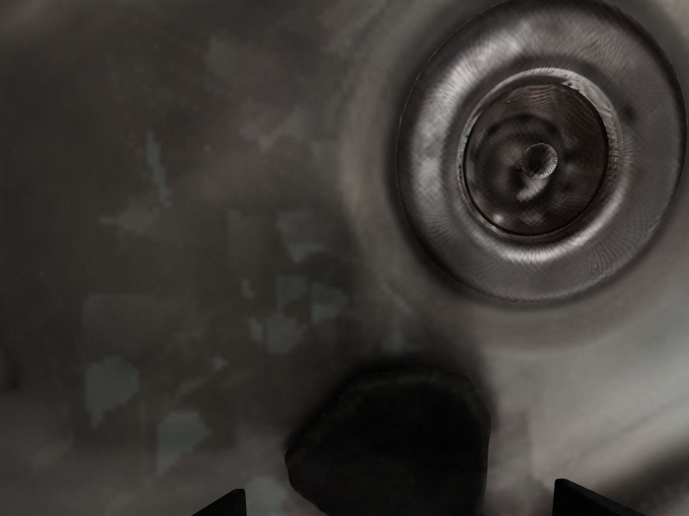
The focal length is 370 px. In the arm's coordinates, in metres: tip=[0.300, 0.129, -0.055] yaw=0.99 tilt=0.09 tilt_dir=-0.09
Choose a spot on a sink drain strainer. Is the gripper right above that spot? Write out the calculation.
Sink drain strainer: pixel (558, 173)
Going straight down, the gripper lands at: (394, 463)
Gap right in the image ≈ 0.062 m
Gap up in the image ≈ 0.096 m
Image right, in the arm's axes = (cos(yaw), sin(yaw)) = (cos(0.99), sin(0.99)) = (0.549, 0.836)
Image up, in the arm's axes = (-sin(yaw), cos(yaw)) = (-0.836, 0.549)
Move = gap right × image right + gap up × image up = 0.062 × (0.549, 0.836) + 0.096 × (-0.836, 0.549) = (-0.046, 0.105) m
Goal = tip + move = (0.300, 0.129) + (-0.046, 0.105) = (0.254, 0.234) m
Length of the move = √((-0.046)² + 0.105²) = 0.115 m
Lined up (within 0.02 m)? 0.115 ≥ 0.02, so no
